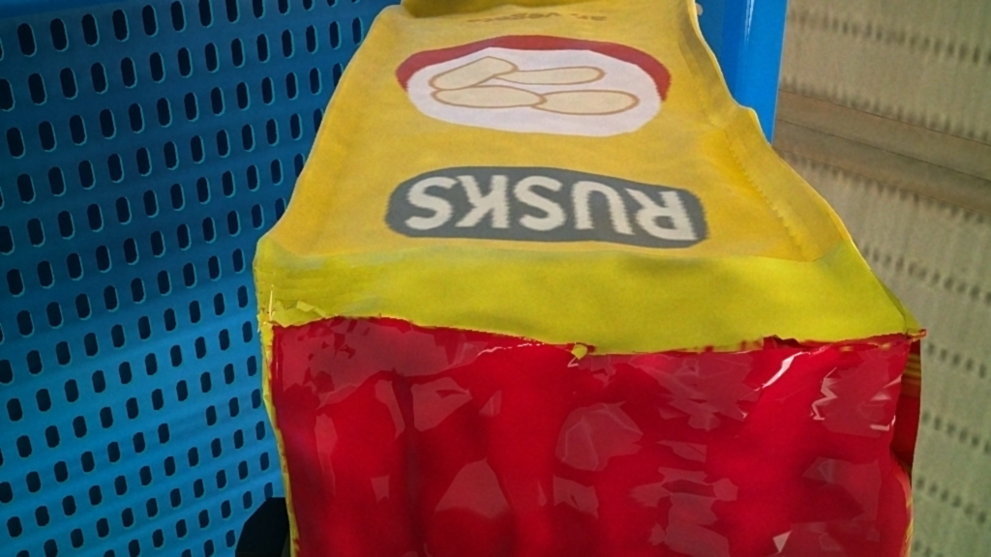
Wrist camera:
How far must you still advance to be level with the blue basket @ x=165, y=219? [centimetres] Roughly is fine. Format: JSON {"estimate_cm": 15}
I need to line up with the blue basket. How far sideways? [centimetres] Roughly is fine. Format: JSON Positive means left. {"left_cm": 10}
